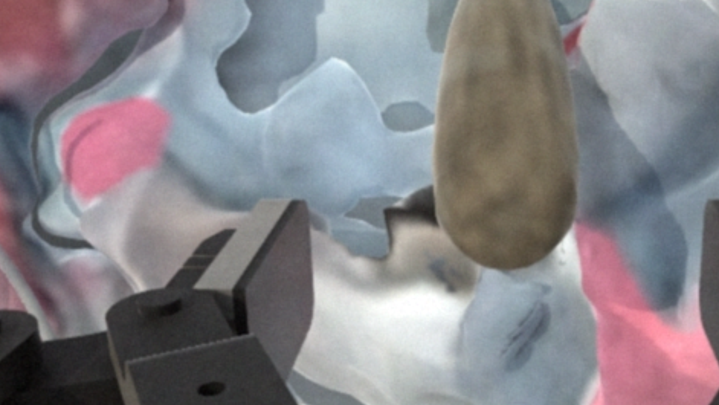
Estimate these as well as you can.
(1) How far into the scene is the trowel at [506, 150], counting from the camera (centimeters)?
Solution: That's 19cm.
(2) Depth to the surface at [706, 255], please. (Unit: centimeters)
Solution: The depth is 15cm.
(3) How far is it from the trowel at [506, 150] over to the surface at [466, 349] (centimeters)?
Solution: About 13cm, straight-line.
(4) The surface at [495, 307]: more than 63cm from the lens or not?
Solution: No.
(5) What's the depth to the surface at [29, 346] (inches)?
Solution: Close to 5in.
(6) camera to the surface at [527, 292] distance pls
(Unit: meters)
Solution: The depth is 0.29m.
